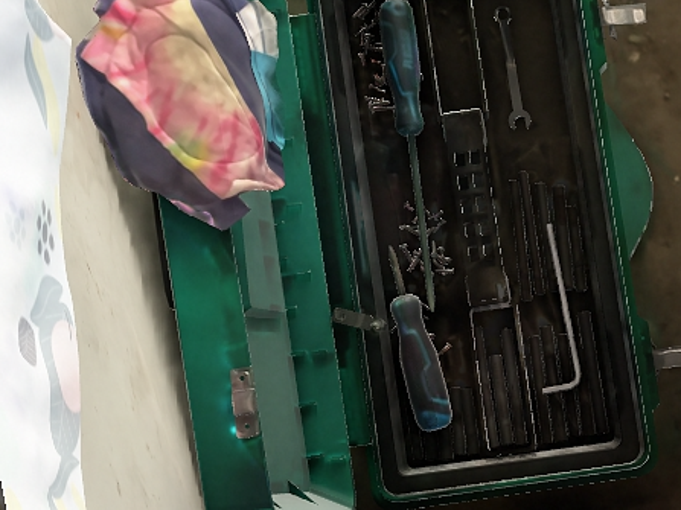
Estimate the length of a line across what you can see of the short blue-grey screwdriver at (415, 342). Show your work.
Real span: about 15.7 cm
Endpoints: (391, 245), (437, 429)
Apparent span = sqrt((437 - 391)^2 + (429 - 245)^2) = 190 px
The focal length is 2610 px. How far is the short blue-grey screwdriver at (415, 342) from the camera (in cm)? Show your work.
Depth = focal length * real span / apparent span = 2610 * 15.7 / 190 = 215.7 cm
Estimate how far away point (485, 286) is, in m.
2.13
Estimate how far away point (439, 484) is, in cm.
211.2
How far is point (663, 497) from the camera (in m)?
2.26
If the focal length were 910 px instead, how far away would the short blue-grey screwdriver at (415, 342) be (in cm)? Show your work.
Depth = focal length * real span / apparent span = 910 * 15.7 / 190 = 75.2 cm
